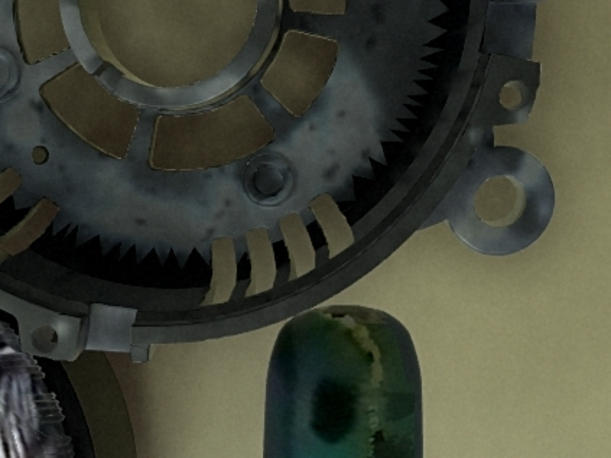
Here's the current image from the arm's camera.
Depth estimate for the surface at 150,244, please. Tell me briefly.
9.3 inches.
Estimate how far the surface at 150,244 lies from the surface at 311,450 in the physical scene. Tell me briefly.
Just about 4.6 inches.
How far does the camera sit from the surface at 32,348? Tell me briefly.
Somewhere near 8.0 inches.
Measure the surface at 78,200 to the surface at 29,65, straight line. Answer in a sentence.
It's about 1.3 inches.
